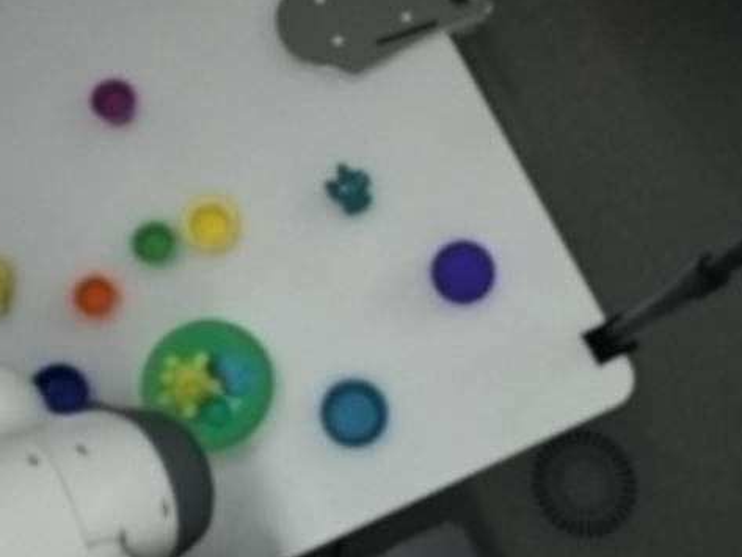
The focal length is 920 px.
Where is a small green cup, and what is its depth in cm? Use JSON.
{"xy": [146, 237], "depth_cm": 117.6}
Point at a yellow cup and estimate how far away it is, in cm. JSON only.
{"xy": [214, 229], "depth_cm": 118.2}
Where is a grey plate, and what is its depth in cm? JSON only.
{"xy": [331, 18], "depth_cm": 125.3}
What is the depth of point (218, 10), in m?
1.280
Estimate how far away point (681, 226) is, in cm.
186.4
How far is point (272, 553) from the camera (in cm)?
106.6
